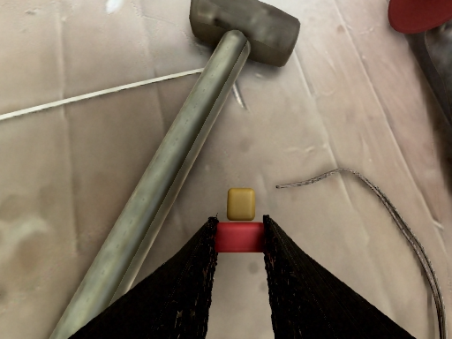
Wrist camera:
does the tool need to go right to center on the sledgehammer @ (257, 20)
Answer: Yep
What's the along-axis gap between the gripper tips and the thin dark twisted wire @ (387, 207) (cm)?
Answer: 5.4 cm
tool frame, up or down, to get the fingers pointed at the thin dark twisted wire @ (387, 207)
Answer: Down
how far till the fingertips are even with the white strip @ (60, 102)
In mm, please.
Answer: 81 mm
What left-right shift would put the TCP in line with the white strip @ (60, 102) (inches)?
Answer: 6.1 in left
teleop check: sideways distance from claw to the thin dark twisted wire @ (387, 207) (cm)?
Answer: 13.9 cm right
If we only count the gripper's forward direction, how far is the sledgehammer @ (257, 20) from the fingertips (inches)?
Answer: 3.8 in
